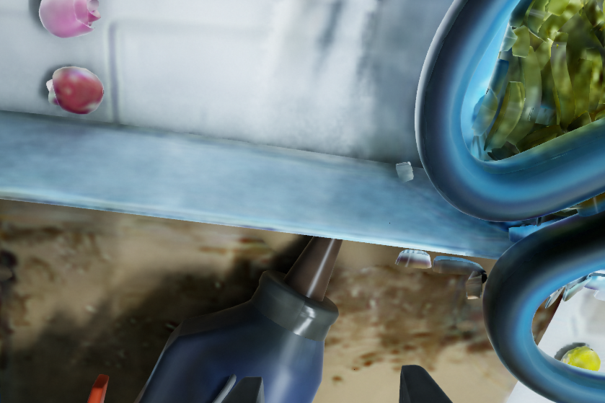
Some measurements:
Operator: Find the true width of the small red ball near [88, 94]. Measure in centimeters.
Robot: 1.1 centimeters
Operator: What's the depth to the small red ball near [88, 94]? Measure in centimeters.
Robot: 14.5 centimeters
